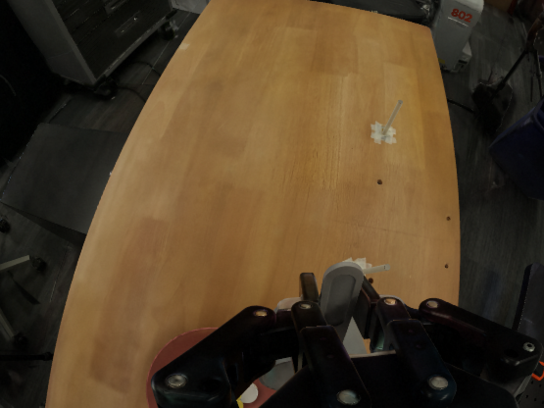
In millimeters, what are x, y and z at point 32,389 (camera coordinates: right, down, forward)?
(-1108, 866, 915)

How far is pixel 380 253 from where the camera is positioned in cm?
42.3

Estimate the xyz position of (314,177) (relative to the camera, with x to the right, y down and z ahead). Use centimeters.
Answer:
(6.6, -4.2, 47.1)

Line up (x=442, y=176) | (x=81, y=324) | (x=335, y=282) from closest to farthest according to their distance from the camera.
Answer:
(x=335, y=282)
(x=81, y=324)
(x=442, y=176)

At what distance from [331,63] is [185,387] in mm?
625

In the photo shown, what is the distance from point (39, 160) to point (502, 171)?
2.092m

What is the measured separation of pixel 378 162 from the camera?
48.2 centimetres

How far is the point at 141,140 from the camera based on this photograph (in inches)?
19.76

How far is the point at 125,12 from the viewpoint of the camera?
1.241 metres

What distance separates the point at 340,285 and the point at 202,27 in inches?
27.52

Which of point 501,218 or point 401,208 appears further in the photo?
point 501,218

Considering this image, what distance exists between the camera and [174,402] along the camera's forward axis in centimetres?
6.8

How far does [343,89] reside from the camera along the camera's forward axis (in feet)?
1.785

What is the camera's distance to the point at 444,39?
144.2cm

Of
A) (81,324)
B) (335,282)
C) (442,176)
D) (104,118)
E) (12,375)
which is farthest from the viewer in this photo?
(104,118)

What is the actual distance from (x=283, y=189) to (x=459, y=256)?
0.994ft

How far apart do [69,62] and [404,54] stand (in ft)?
4.948

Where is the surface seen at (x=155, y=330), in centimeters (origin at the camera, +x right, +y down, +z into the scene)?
(-16.3, 17.7, 38.1)

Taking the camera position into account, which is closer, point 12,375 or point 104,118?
point 12,375

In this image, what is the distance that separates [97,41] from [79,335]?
141.0 cm

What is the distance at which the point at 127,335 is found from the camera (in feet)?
1.235

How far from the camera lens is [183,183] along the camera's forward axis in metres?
0.468

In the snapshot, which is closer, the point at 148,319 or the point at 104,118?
the point at 148,319
